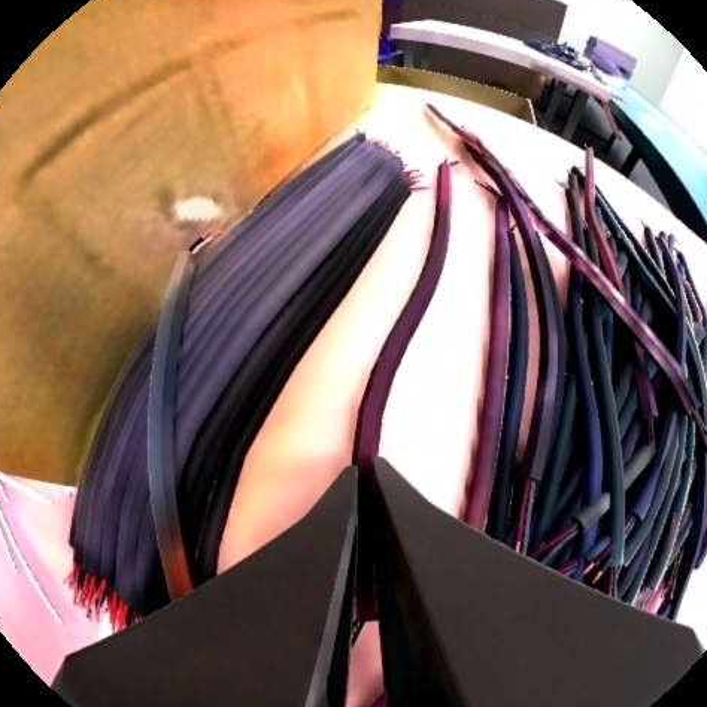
Q: Distance of the dark purple wire near column 425, row 291 from the lens, in centimeters? Digits only.
A: 10.2
Q: How much farther off is the spot at column 543, row 184 than the spot at column 528, row 455, in centimeters? Digits only.
A: 7.0
Q: Give an estimate of the distance between the dark purple wire near column 425, row 291 and the spot at column 527, row 222. In centimeters, please. Digits only.
A: 5.7
Q: Distance of the spot at column 527, row 222 from the lens, in centimeters? Digits only.
A: 10.6
Q: Tell me the distance from the viewpoint to the spot at column 570, row 425. In centimeters, please. Digits only.
A: 7.9
Q: In this picture, how far from the camera is the spot at column 558, row 242, in centimeters? Digits only.
A: 10.5
